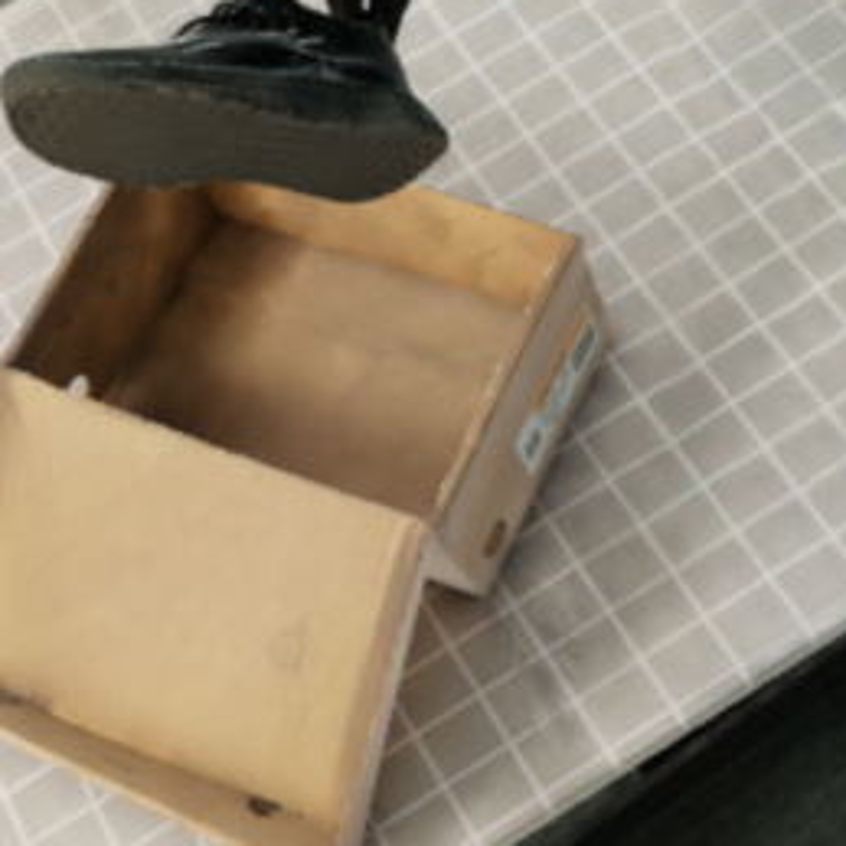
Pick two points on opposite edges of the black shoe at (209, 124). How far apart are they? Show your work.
Physical size ≈ 19.3 cm
Endpoints: (88, 177), (391, 45)
Apparent size = sqrt((391 - 88)^2 + (177 - 45)^2) = 331 px
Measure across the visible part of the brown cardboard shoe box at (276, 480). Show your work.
Physical size ≈ 34.2 cm
Endpoints: (6, 347), (489, 585)
Apparent size = sqrt((489 - 6)^2 + (585 - 347)^2) = 538 px
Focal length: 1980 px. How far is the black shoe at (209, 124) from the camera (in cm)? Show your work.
Depth = focal length * physical size / apparent size = 1980 * 19.3 / 331 = 115.5 cm
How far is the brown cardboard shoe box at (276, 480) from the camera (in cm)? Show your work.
Depth = focal length * physical size / apparent size = 1980 * 34.2 / 538 = 125.9 cm
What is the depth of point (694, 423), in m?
1.296
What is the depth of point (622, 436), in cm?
129.9
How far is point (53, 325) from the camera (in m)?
1.277
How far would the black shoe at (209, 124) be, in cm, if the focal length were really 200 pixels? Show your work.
Depth = focal length * physical size / apparent size = 200 * 19.3 / 331 = 11.7 cm
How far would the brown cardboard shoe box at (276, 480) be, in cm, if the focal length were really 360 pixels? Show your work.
Depth = focal length * physical size / apparent size = 360 * 34.2 / 538 = 22.9 cm
